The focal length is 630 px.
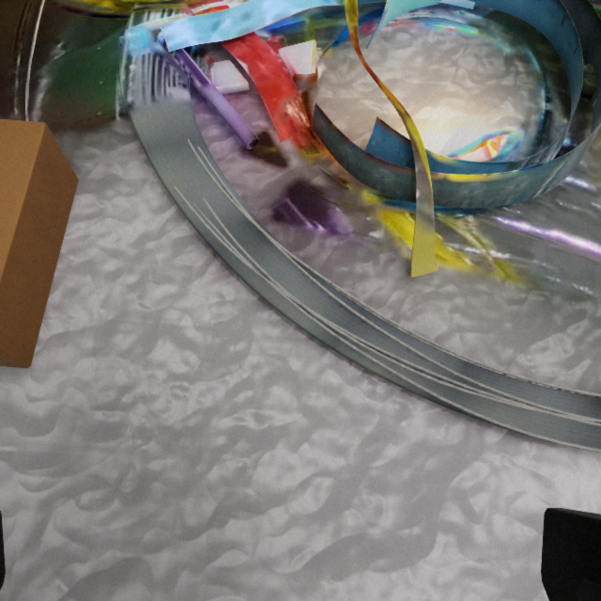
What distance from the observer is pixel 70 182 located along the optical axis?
241 millimetres

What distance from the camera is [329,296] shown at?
0.226 metres

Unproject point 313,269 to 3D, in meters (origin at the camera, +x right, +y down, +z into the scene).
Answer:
(0.005, -0.011, 0.228)

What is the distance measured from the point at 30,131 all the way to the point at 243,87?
0.088m

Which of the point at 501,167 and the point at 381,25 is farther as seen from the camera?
the point at 381,25

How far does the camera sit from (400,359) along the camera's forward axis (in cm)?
21.6

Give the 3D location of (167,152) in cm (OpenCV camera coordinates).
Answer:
(-5.2, -5.8, 24.9)

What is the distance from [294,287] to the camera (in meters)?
0.227

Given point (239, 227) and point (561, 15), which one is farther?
point (561, 15)

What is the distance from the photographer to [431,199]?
8.87 inches

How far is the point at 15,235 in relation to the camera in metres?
0.201

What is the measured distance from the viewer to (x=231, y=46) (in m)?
0.265

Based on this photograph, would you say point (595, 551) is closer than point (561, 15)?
Yes

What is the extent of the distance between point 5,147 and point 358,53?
0.128 m

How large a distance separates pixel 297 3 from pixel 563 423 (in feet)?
0.635

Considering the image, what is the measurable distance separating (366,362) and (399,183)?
7.0cm

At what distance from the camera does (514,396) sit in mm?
212
